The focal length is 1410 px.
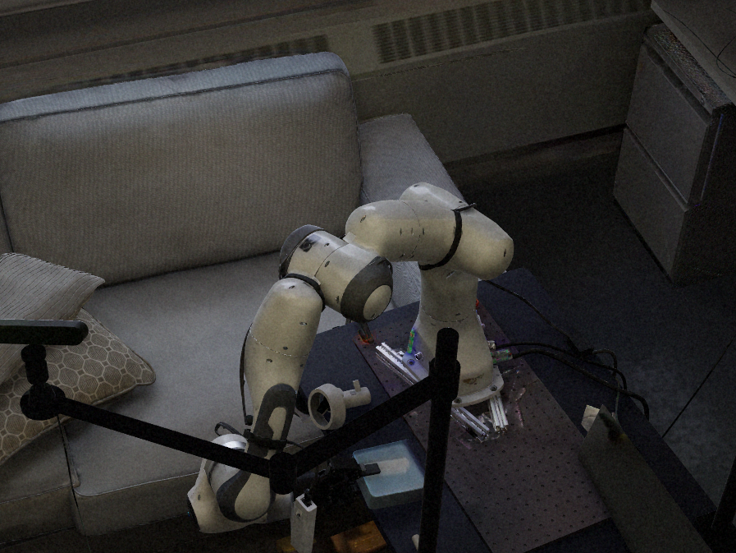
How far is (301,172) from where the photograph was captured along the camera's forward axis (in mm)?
3604

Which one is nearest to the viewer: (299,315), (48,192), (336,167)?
(299,315)

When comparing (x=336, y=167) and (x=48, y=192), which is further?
(x=336, y=167)

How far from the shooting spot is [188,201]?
3530mm

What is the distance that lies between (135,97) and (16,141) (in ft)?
1.010

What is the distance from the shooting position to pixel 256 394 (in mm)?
2382

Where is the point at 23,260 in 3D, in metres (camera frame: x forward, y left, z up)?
(3.233, 0.792, 0.036)

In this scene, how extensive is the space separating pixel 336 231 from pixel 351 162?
0.190 meters

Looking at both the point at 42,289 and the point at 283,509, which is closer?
the point at 283,509

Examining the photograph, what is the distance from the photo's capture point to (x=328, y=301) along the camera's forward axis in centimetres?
240.4

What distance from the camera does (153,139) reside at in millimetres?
3461

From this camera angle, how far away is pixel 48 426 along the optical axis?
3094 millimetres

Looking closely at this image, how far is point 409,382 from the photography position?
2.887 meters

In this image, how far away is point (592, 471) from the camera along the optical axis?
2706 mm

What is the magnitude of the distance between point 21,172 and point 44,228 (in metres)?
0.149

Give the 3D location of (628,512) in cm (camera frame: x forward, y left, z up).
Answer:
(264.4, -48.5, -43.8)

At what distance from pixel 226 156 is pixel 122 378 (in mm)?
648
